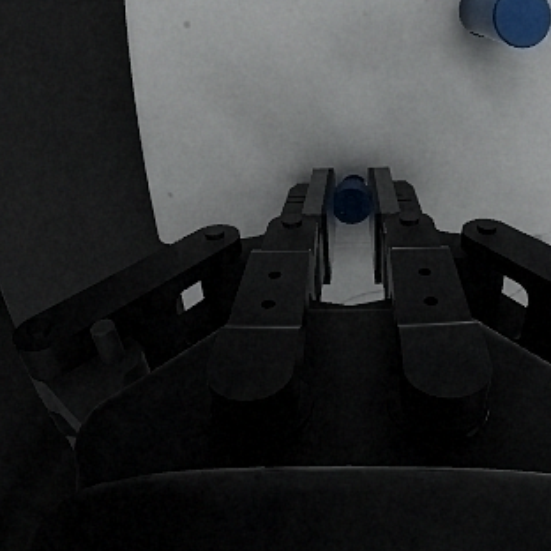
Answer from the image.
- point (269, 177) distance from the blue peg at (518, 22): 96 mm.
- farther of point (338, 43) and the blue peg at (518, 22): Point (338, 43).
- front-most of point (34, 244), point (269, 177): Point (269, 177).
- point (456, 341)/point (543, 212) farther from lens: Point (543, 212).
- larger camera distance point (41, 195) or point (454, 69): Point (41, 195).
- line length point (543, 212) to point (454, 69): 64 mm.
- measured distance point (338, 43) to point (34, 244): 178 mm.
